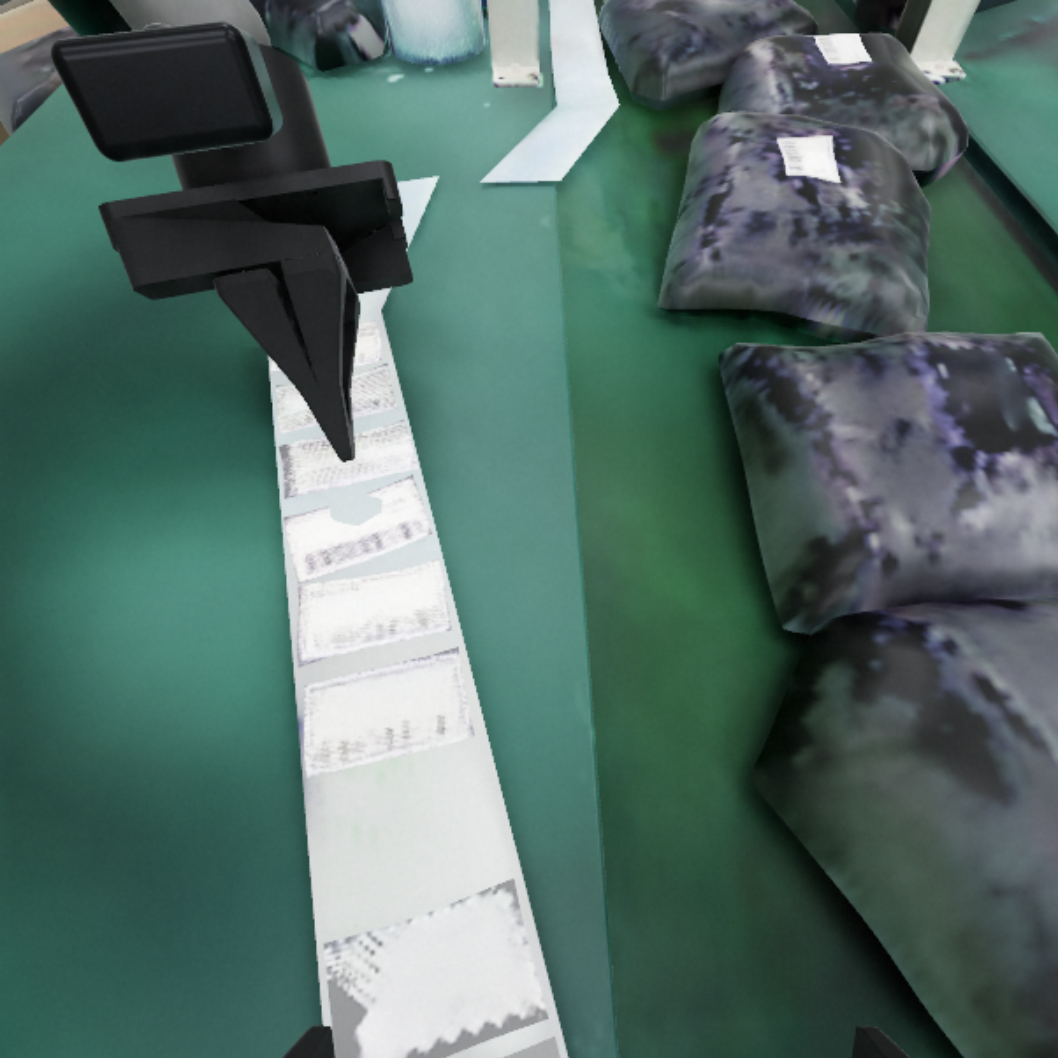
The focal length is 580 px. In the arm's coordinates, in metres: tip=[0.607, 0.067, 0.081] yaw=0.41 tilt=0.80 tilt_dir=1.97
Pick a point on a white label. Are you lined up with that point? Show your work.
White label: pixel (422, 693)
Going straight down, the gripper lands at: (578, 997)
Gap right in the picture ≈ -0.054 m
Gap up in the picture ≈ 0.088 m
Picture right, in the arm's axes = (cos(yaw), sin(yaw)) = (cos(0.41), sin(0.41)) = (0.917, 0.399)
Picture up, in the arm's axes = (-sin(yaw), cos(yaw)) = (-0.399, 0.917)
Move = gap right × picture right + gap up × picture up = -0.054 × (0.917, 0.399) + 0.088 × (-0.399, 0.917) = (-0.085, 0.059) m
Goal = tip + move = (0.607, 0.067) + (-0.085, 0.059) = (0.522, 0.126) m
Length of the move = √((-0.085)² + 0.059²) = 0.103 m
Lined up (within 0.02 m)? 0.103 ≥ 0.02, so no
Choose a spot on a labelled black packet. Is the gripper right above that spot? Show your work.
Labelled black packet: pixel (770, 190)
Going straight down, the gripper lands at: (578, 997)
Gap right in the picture ≈ 0.121 m
Gap up in the picture ≈ 0.389 m
Picture right, in the arm's axes = (cos(yaw), sin(yaw)) = (cos(0.41), sin(0.41)) = (0.917, 0.399)
Picture up, in the arm's axes = (-sin(yaw), cos(yaw)) = (-0.399, 0.917)
Move = gap right × picture right + gap up × picture up = 0.121 × (0.917, 0.399) + 0.389 × (-0.399, 0.917) = (-0.044, 0.405) m
Goal = tip + move = (0.607, 0.067) + (-0.044, 0.405) = (0.563, 0.472) m
Length of the move = √((-0.044)² + 0.405²) = 0.407 m
Lined up (within 0.02 m)? 0.407 ≥ 0.02, so no
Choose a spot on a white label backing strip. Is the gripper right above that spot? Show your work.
White label backing strip: pixel (426, 805)
Going straight down, the gripper lands at: (578, 997)
Gap right in the picture ≈ -0.049 m
Gap up in the picture ≈ 0.051 m
Picture right, in the arm's axes = (cos(yaw), sin(yaw)) = (cos(0.41), sin(0.41)) = (0.917, 0.399)
Picture up, in the arm's axes = (-sin(yaw), cos(yaw)) = (-0.399, 0.917)
Move = gap right × picture right + gap up × picture up = -0.049 × (0.917, 0.399) + 0.051 × (-0.399, 0.917) = (-0.065, 0.027) m
Goal = tip + move = (0.607, 0.067) + (-0.065, 0.027) = (0.542, 0.094) m
Length of the move = √((-0.065)² + 0.027²) = 0.070 m
Lined up (within 0.02 m)? 0.070 ≥ 0.02, so no
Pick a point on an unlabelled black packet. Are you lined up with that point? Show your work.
Unlabelled black packet: pixel (847, 498)
Going straight down, the gripper lands at: (578, 997)
Gap right in the picture ≈ 0.112 m
Gap up in the picture ≈ 0.164 m
Picture right, in the arm's axes = (cos(yaw), sin(yaw)) = (cos(0.41), sin(0.41)) = (0.917, 0.399)
Picture up, in the arm's axes = (-sin(yaw), cos(yaw)) = (-0.399, 0.917)
Move = gap right × picture right + gap up × picture up = 0.112 × (0.917, 0.399) + 0.164 × (-0.399, 0.917) = (0.037, 0.195) m
Goal = tip + move = (0.607, 0.067) + (0.037, 0.195) = (0.644, 0.262) m
Length of the move = √(0.037² + 0.195²) = 0.198 m
Lined up (within 0.02 m)? 0.198 ≥ 0.02, so no
